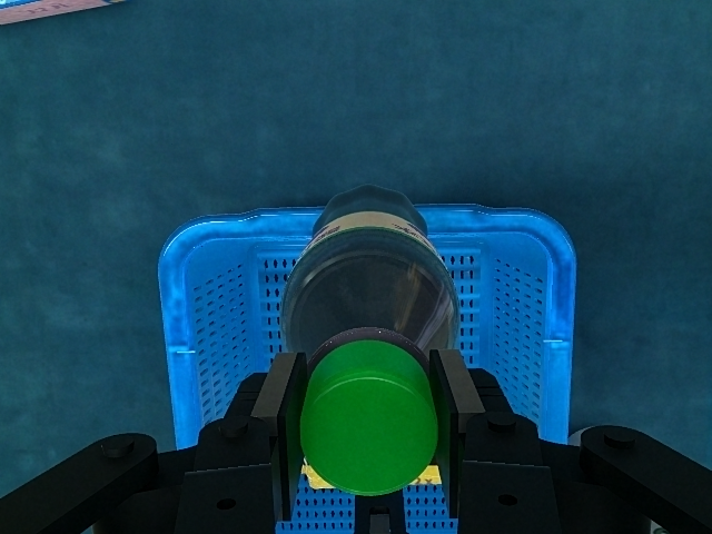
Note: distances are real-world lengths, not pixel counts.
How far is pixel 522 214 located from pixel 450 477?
307mm

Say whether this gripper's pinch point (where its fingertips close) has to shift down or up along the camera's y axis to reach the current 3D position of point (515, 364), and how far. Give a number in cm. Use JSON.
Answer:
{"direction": "down", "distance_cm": 4.2}

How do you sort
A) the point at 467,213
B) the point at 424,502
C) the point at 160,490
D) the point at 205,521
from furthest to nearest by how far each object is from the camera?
1. the point at 424,502
2. the point at 467,213
3. the point at 160,490
4. the point at 205,521

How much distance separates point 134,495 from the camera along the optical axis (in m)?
0.104

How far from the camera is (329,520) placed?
577 millimetres

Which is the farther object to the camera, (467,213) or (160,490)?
(467,213)

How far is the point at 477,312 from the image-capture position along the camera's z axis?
0.528 meters

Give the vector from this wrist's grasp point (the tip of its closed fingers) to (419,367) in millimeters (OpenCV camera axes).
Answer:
(12, -7, 3)

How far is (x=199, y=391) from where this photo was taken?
1.482ft

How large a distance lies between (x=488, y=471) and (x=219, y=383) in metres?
0.415

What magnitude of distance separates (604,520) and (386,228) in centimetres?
13.2

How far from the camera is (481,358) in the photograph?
1.763ft

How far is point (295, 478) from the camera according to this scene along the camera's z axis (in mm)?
133

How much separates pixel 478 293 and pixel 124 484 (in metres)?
0.445

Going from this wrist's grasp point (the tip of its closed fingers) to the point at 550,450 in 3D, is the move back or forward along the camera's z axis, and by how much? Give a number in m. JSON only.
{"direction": "back", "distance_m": 0.038}

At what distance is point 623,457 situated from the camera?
10.1 cm

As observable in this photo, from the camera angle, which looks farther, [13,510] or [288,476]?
[288,476]

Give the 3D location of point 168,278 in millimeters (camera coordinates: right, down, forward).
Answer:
(-122, 8, 424)

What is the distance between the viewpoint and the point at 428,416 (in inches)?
5.50

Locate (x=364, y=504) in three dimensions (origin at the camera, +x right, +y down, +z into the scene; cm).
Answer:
(0.4, 11.6, 31.8)

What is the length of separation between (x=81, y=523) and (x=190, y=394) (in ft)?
1.183

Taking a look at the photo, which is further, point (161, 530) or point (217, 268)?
point (217, 268)

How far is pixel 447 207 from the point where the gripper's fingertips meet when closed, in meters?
0.272

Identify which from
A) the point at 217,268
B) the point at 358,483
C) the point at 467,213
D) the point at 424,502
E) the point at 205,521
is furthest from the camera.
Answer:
the point at 424,502

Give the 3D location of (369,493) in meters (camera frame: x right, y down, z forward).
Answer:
(0.003, 0.050, 0.144)

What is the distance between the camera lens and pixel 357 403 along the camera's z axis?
0.139 metres

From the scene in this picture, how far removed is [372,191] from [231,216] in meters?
0.121
